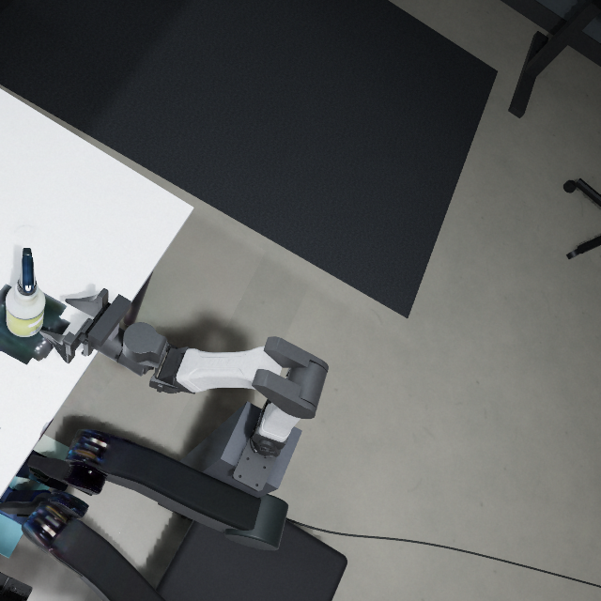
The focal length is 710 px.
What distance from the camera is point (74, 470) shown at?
5.170ft

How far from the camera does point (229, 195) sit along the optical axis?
262.6 cm

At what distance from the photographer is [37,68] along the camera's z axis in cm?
254.3

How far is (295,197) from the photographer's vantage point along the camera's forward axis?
8.951 ft

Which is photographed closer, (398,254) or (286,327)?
(286,327)

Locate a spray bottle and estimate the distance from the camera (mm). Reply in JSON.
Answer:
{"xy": [23, 318], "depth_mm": 1334}

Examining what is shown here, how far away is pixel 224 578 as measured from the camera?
5.487 ft

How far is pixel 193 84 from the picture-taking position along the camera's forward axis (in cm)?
276.3

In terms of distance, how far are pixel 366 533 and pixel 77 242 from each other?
1.38 metres

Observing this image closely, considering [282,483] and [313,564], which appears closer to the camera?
[313,564]

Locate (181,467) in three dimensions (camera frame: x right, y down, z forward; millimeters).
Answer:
(-271, 380, 1615)

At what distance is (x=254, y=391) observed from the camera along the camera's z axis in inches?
93.49

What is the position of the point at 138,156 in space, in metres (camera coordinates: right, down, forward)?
(-0.584, -0.520, 2.553)

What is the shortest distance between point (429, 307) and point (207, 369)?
1.70 m

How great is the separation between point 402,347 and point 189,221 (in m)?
0.91

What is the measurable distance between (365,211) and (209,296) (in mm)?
765

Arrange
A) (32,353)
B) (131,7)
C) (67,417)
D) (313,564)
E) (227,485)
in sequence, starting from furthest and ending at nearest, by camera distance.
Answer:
(131,7), (67,417), (313,564), (227,485), (32,353)

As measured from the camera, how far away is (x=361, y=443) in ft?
8.01
